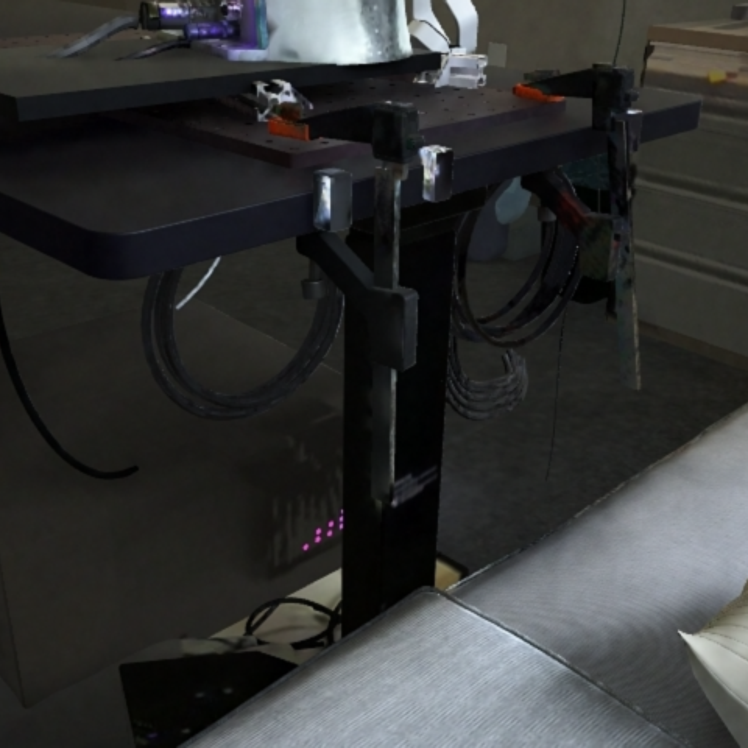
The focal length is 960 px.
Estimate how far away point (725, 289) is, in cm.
208.3
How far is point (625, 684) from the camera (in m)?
0.646
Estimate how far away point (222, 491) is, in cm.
104.5
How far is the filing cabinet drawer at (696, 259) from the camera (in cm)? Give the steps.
True span ≈ 30.7 cm
Edges: (678, 333), (710, 202)
Apparent span = √((710 − 678)² + (333 − 202)²) = 135 px
Depth = focal length × true span / apparent span = 960 × 30.7 / 135 = 218.3 cm
